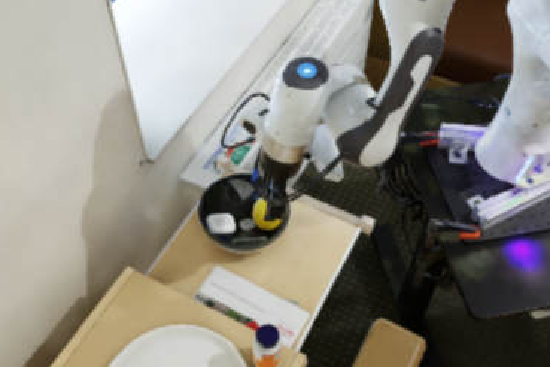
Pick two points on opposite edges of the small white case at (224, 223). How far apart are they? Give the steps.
True span ≈ 5.9 cm
Edge pixels: (207, 223), (235, 223)
Span in pixels = 235 - 207 = 28 px
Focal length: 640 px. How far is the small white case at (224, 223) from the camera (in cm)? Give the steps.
Distance from the camera = focal length * true span / span in pixels = 640 * 5.9 / 28 = 134.9 cm
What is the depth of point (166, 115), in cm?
145.7
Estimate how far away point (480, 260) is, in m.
1.297
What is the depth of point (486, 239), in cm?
131.4
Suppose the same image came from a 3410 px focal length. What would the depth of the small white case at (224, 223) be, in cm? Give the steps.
Distance from the camera = focal length * true span / span in pixels = 3410 * 5.9 / 28 = 718.5 cm
